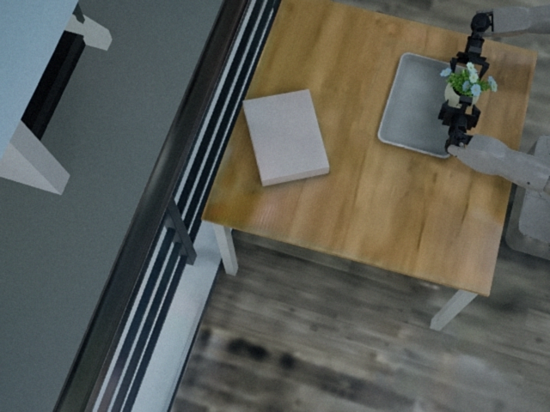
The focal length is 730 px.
[INFO] depth of the pale flat box located at (282, 142): 2.6 m
[INFO] depth of the spot at pixel (214, 80): 2.5 m
[INFO] depth of the spot at pixel (371, 8): 3.8 m
[INFO] depth of the spot at pixel (333, 314): 3.2 m
[INFO] depth of the spot at pixel (391, 311): 3.2 m
[INFO] depth of the potted plant located at (467, 81): 2.5 m
